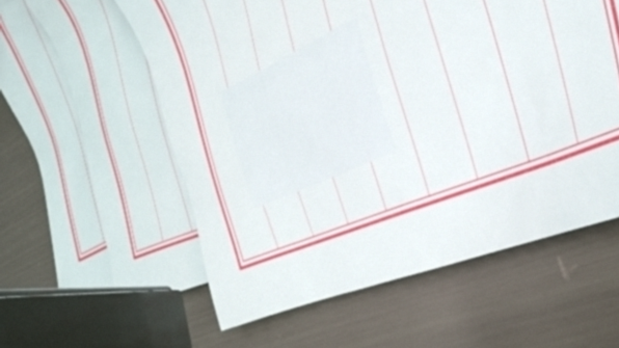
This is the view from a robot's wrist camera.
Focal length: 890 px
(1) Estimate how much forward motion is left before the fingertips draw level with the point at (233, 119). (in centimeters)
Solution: 15.5
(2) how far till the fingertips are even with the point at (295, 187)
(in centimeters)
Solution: 13.3
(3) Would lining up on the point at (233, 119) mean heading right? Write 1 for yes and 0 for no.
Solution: 0
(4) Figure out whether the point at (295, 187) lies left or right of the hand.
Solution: left
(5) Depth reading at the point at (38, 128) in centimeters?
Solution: 36.3
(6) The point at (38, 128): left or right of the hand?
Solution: left
